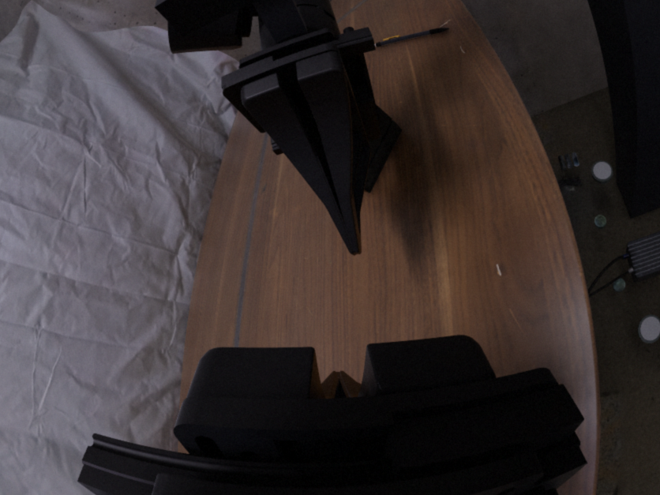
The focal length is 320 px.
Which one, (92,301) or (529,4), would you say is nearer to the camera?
(92,301)

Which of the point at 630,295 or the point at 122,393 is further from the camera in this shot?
the point at 630,295

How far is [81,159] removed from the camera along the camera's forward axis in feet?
1.865

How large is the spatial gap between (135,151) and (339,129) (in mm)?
743

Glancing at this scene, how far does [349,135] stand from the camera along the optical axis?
0.158 meters

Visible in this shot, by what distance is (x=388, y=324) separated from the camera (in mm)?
281

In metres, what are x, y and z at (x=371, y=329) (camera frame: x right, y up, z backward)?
(0.039, -0.078, -0.294)

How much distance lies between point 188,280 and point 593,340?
767mm

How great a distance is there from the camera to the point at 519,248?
21.2 centimetres

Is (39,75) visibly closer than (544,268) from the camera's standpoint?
No

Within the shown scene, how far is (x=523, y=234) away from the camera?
21.2 cm

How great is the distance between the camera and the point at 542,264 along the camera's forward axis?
19.4 cm

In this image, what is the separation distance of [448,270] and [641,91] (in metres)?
0.544

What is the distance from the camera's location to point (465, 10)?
326 mm

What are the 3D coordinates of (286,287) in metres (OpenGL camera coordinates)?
(-0.059, -0.054, -0.419)

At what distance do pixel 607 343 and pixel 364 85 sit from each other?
1.030 m

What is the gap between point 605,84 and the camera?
2.627 ft
